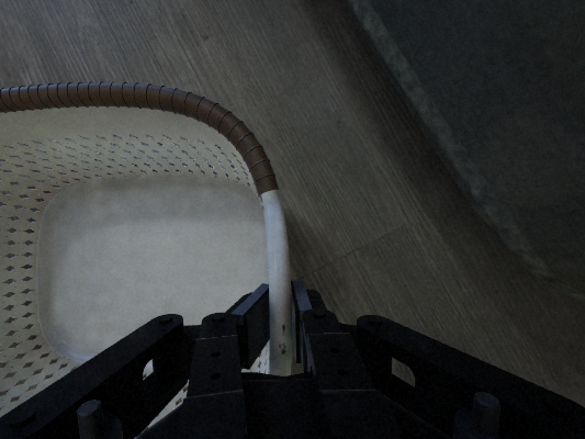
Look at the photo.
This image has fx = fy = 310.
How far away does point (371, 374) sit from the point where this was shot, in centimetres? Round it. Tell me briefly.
The camera sees point (371, 374) at a depth of 11 cm.
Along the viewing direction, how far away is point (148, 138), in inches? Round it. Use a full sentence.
Seen from the camera, point (148, 138) lies at a depth of 8 in.
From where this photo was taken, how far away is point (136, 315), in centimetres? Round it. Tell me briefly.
The camera is separated from point (136, 315) by 30 cm.
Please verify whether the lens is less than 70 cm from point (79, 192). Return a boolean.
True
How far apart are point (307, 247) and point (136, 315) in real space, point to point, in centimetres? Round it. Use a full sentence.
The segment joining point (307, 247) and point (136, 315) has a length of 18 cm.
